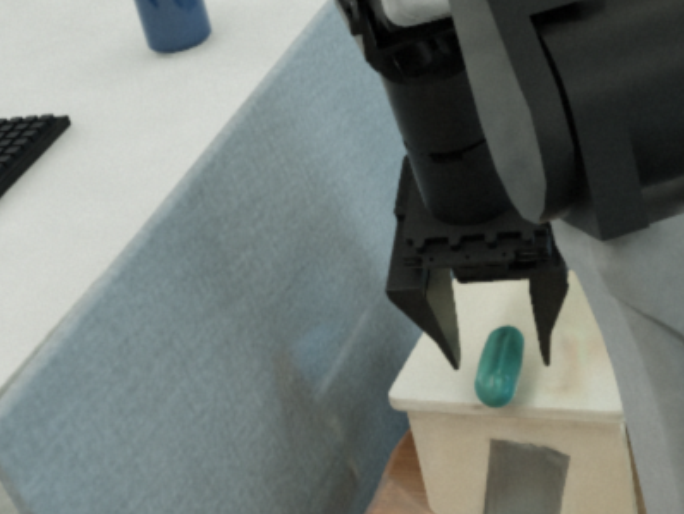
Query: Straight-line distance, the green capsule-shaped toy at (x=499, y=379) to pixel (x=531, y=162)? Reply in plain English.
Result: 38.7 centimetres or so.
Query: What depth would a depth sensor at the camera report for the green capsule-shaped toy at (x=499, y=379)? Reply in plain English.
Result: 77.4 centimetres.
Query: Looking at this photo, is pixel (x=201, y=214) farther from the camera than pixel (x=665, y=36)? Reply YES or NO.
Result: YES
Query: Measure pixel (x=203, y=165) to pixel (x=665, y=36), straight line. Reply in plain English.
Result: roughly 53.1 centimetres
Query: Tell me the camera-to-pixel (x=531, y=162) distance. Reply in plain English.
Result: It's 40.0 centimetres away.
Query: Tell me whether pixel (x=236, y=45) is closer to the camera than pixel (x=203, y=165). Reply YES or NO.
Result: NO
